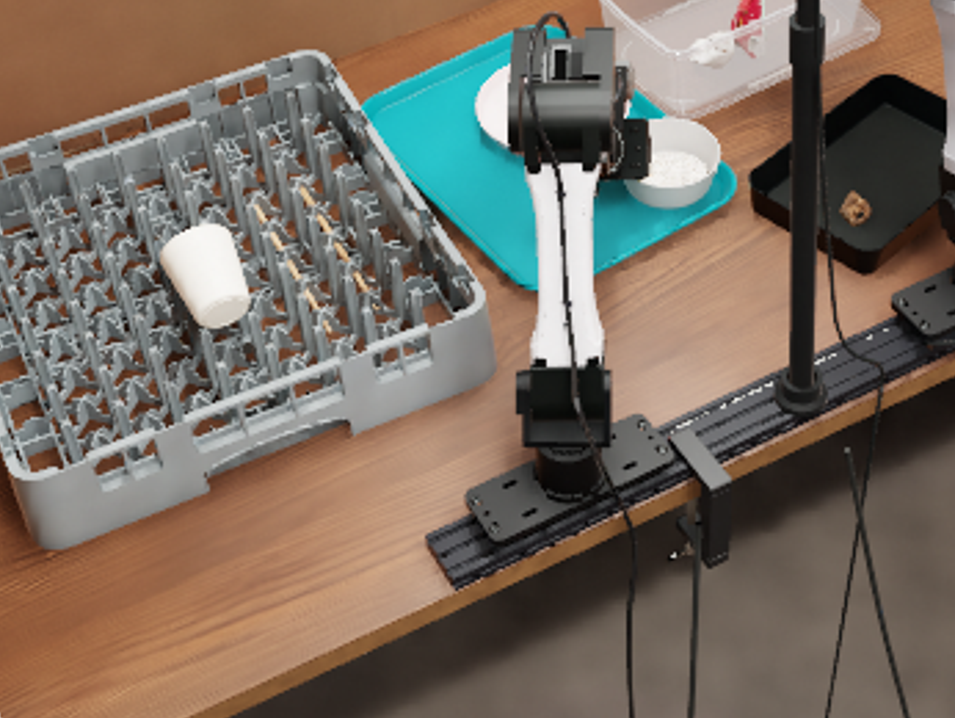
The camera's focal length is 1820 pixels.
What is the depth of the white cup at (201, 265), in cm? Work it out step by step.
Real span ≈ 10.2 cm
Edges: (189, 229), (221, 325)
Span in pixels = sqrt((221 - 189)^2 + (325 - 229)^2) = 101 px
Depth = focal length * real span / span in pixels = 1820 * 10.2 / 101 = 183.8 cm
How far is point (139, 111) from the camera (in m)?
2.079
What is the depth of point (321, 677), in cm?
252.6
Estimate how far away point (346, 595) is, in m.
1.717
